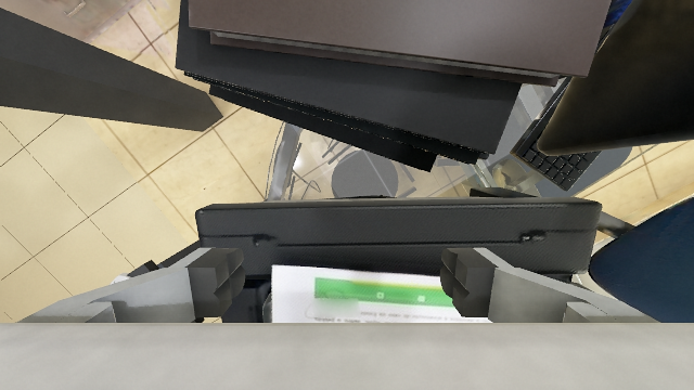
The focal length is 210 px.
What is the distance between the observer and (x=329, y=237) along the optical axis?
15.8 cm

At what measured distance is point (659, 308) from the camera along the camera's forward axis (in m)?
0.493

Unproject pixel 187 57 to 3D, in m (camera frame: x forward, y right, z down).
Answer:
(0.188, -0.141, -0.121)

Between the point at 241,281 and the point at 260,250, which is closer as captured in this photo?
the point at 241,281

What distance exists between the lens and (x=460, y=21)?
0.156 meters

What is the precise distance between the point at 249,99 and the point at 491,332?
313 mm

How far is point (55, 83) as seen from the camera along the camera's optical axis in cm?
49.0

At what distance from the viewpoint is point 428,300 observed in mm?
154

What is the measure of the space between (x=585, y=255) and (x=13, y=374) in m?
0.257

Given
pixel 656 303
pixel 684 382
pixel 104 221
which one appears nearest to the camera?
pixel 684 382

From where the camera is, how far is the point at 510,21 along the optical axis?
15.6cm

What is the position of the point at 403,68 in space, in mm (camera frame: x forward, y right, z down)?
(188, 50, -112)

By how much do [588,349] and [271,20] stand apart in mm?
215

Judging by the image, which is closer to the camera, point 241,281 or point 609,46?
point 241,281

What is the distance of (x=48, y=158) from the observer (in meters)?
1.148

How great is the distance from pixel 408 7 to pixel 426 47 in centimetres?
3.0

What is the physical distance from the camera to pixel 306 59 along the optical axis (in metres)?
0.187

